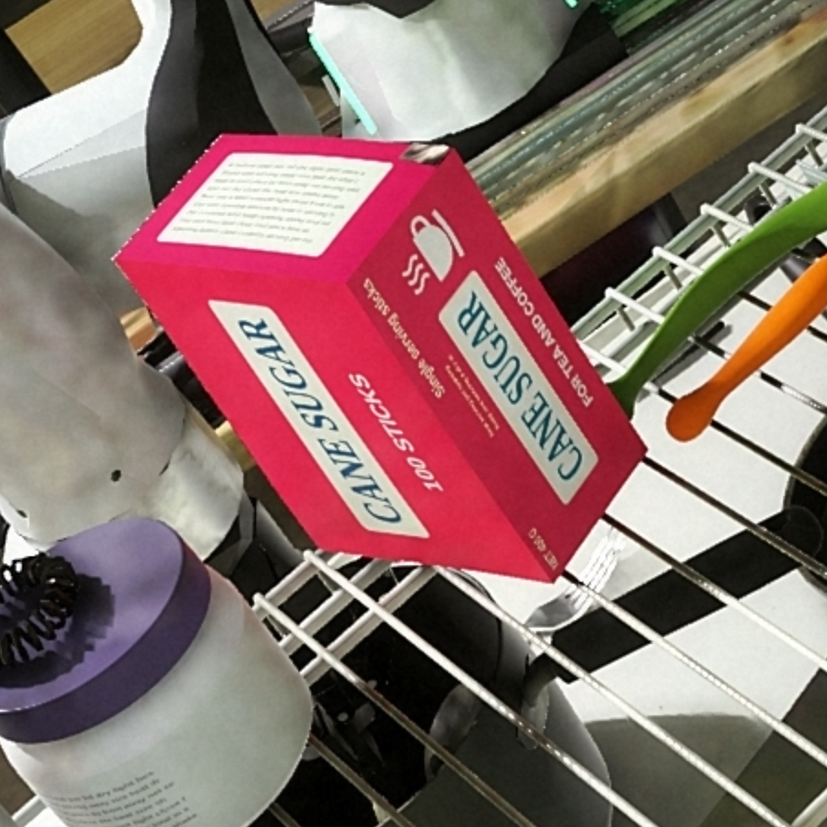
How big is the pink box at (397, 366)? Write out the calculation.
Real span ~ 19.3 cm
Opposite edges: (235, 135), (549, 583)
Apparent span = sqrt((549 - 235)**2 + (583 - 135)**2) = 547 px
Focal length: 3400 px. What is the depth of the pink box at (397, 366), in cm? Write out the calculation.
Depth = focal length * real span / apparent span = 3400 * 19.3 / 547 = 120.0 cm
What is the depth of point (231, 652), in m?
1.137
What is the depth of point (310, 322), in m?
1.133
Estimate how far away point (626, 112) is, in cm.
209.8
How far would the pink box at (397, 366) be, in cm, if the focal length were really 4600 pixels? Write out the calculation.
Depth = focal length * real span / apparent span = 4600 * 19.3 / 547 = 162.3 cm
